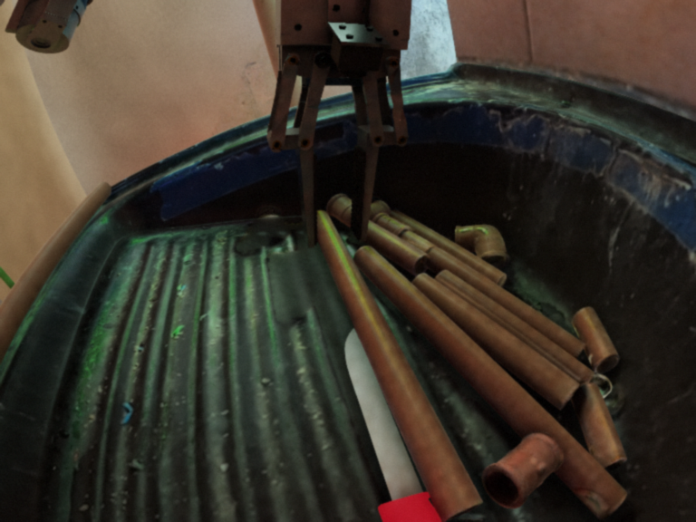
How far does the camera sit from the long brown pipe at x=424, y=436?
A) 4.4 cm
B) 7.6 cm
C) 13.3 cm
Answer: C)
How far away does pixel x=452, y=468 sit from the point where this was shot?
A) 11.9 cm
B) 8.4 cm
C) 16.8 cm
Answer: A)
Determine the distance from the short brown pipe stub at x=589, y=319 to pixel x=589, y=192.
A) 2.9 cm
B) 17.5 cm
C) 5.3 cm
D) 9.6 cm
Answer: D)
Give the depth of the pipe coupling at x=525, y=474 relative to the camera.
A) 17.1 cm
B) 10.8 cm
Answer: B)
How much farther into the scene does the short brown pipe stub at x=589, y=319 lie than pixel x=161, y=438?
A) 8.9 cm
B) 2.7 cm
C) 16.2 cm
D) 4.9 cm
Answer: D)
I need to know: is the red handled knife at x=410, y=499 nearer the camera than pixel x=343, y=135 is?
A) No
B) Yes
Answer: B)
